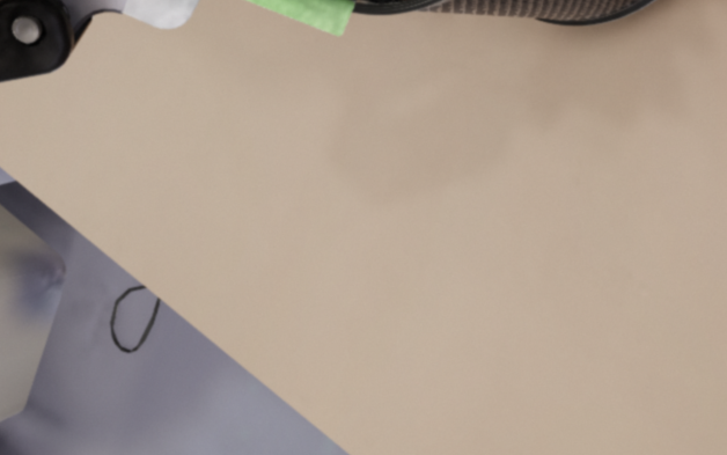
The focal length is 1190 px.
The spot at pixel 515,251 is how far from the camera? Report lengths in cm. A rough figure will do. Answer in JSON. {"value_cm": 35}
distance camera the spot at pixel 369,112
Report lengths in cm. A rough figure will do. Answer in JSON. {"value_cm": 37}
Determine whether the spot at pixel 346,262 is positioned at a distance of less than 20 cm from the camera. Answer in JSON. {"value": false}
